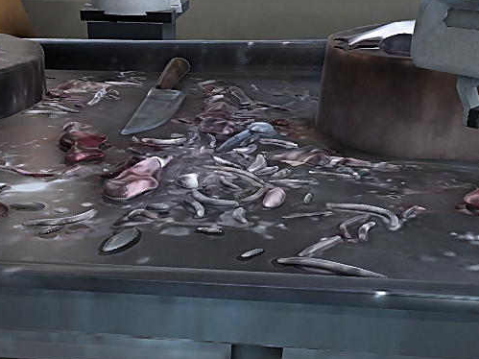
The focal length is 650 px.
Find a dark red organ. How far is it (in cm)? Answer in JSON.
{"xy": [90, 142], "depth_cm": 71.5}
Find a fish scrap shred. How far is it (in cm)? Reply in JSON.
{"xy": [348, 207], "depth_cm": 58.0}
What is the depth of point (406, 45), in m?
0.68
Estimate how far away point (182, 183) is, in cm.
62.0
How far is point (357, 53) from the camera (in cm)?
70.6
